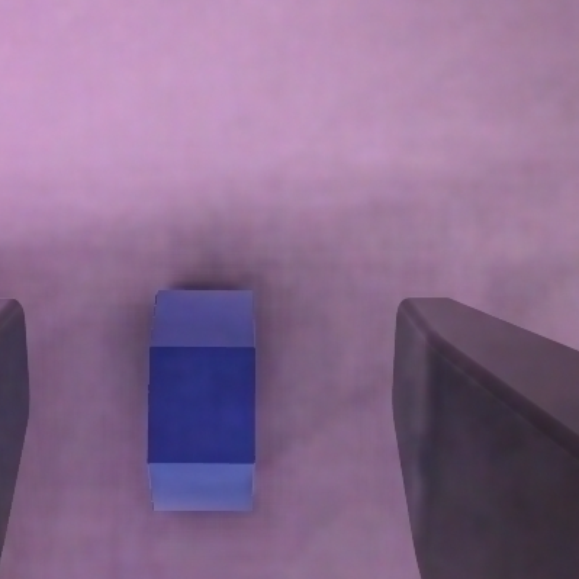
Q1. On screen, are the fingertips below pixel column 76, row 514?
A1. no

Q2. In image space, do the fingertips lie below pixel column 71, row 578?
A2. no

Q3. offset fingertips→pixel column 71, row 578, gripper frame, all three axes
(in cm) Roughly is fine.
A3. left: 2, down: 3, forward: 2

